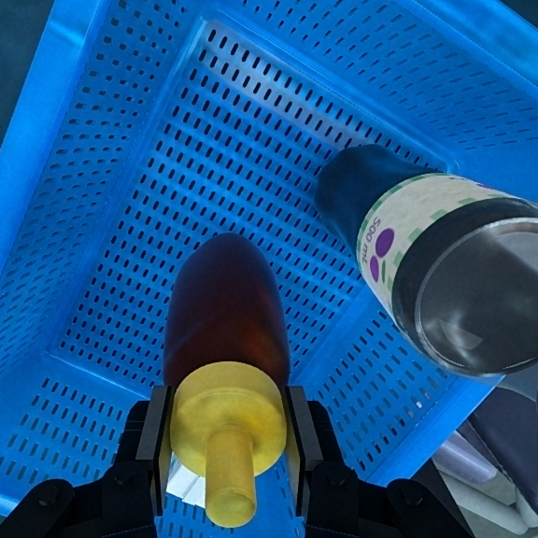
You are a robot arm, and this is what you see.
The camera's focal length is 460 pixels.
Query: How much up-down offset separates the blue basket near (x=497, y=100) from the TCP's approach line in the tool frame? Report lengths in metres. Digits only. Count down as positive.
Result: -0.102
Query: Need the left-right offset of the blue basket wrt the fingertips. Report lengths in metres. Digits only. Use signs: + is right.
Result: 0.126
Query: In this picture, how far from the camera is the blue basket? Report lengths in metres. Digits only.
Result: 0.213
